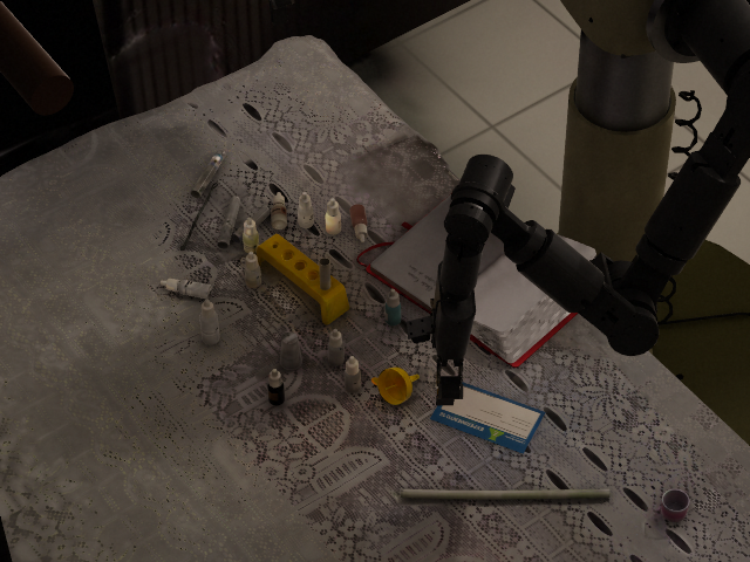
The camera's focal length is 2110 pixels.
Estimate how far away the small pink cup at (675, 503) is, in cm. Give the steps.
Physical size ≈ 4.4 cm
Edges: (675, 489), (675, 521)
Apparent size = 521 − 489 = 32 px
Distance = focal length × physical size / apparent size = 2110 × 4.4 / 32 = 290.1 cm
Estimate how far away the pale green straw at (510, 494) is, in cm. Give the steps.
Physical size ≈ 28.1 cm
Edges: (400, 494), (609, 494)
Apparent size = 609 − 400 = 209 px
Distance = focal length × physical size / apparent size = 2110 × 28.1 / 209 = 283.7 cm
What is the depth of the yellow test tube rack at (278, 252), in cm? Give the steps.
Physical size ≈ 16.2 cm
Edges: (263, 241), (343, 313)
Apparent size = √((343 − 263)² + (313 − 241)²) = 108 px
Distance = focal length × physical size / apparent size = 2110 × 16.2 / 108 = 316.5 cm
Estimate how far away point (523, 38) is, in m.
4.583
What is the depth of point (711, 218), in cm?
262.1
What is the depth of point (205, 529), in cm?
282.9
